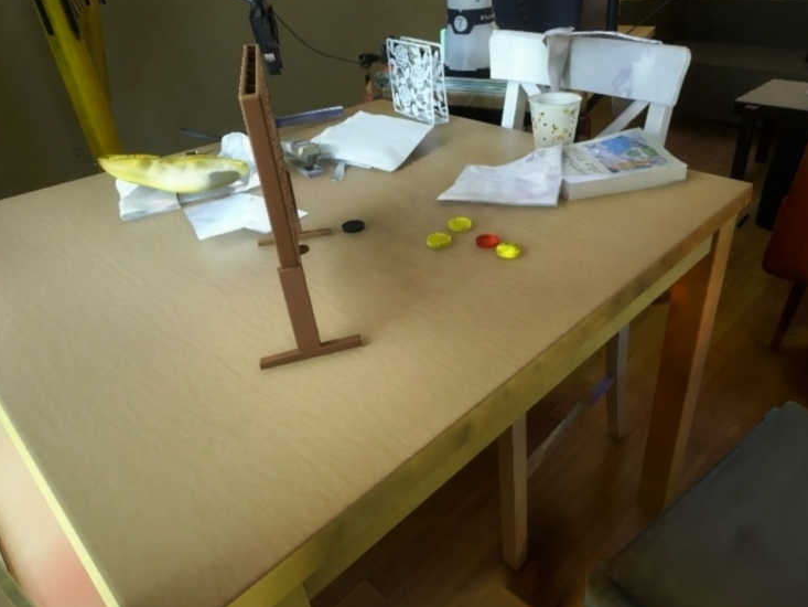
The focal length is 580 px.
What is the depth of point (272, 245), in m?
0.77
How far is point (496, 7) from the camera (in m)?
1.76
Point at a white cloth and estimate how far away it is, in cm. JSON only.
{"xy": [553, 42], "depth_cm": 108.8}
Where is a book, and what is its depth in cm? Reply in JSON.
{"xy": [621, 159], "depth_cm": 92.1}
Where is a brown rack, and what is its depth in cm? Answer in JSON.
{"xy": [254, 110], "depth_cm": 44.5}
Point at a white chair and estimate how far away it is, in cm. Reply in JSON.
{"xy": [649, 80], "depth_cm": 101.4}
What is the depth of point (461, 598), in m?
1.11
